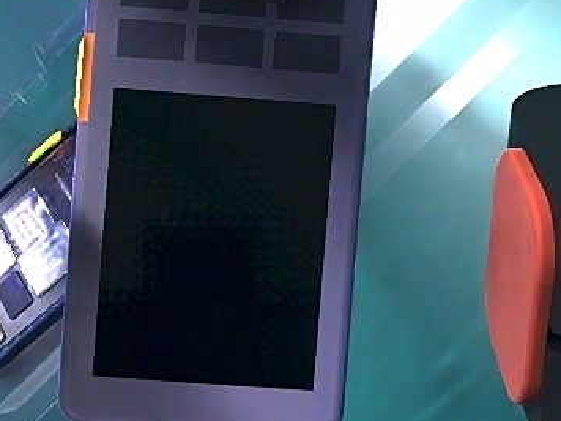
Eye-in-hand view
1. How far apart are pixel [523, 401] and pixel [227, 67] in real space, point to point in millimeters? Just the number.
78
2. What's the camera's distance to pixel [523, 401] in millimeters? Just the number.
167
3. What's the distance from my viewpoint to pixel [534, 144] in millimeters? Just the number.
168
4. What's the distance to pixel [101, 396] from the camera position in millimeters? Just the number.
206
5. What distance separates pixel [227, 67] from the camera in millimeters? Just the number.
202
